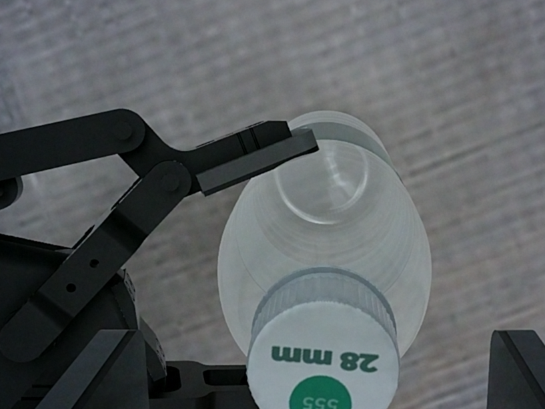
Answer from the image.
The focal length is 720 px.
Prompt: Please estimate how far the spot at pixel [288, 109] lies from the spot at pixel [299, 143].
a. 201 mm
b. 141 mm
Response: b

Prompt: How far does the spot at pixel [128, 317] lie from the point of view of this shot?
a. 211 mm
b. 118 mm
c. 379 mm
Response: a

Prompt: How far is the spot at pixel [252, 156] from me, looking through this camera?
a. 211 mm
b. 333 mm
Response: a

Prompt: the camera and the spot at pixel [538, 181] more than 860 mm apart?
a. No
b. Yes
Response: a

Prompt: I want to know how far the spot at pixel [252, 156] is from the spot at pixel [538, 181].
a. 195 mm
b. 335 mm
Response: a

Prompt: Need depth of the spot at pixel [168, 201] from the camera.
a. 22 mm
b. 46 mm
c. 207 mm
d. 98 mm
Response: c

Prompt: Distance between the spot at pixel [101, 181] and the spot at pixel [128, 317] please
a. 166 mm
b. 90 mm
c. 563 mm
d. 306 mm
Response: a

